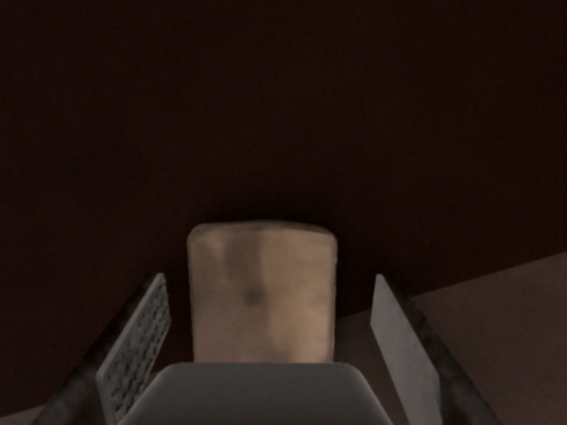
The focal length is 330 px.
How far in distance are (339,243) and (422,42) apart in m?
0.09

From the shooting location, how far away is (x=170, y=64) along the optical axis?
0.441 ft

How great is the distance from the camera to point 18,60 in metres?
0.13

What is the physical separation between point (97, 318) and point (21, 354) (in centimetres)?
3.9

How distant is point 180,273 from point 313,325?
6.1 centimetres

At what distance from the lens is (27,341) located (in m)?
0.15

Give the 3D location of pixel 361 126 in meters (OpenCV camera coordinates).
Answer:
(0.032, -0.036, 0.139)

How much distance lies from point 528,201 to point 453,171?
3.5 cm

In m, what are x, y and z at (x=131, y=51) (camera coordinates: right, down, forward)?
(-0.061, -0.065, 0.134)

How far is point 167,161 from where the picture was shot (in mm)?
139

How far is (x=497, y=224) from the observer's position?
0.476ft

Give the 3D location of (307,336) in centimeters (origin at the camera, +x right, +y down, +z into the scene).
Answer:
(1.0, 4.9, 13.3)

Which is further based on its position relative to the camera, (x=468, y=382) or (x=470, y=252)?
(x=470, y=252)

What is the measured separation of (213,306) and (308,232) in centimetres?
4.7

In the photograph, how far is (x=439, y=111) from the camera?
5.48 inches

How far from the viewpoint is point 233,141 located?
0.454ft

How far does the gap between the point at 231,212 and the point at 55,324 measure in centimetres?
9.3

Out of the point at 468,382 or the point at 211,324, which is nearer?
the point at 468,382

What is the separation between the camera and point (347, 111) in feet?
0.45

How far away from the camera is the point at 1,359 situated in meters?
0.15

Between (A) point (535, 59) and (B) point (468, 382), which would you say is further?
(A) point (535, 59)
